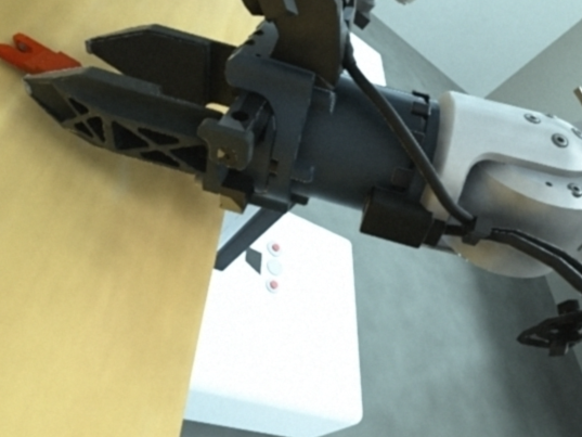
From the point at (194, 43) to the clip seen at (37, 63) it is 6.2 cm.
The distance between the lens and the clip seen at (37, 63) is 18.1 cm.
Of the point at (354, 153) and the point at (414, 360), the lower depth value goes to the point at (354, 153).
